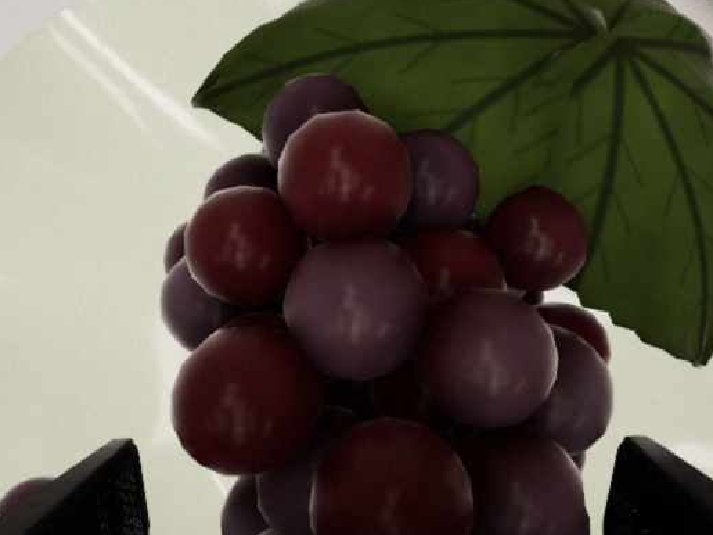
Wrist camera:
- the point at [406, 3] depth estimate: 10.9 centimetres
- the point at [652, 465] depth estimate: 9.6 centimetres
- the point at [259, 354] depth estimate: 7.7 centimetres
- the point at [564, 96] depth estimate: 10.4 centimetres
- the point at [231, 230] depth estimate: 9.1 centimetres
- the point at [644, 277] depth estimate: 10.8 centimetres
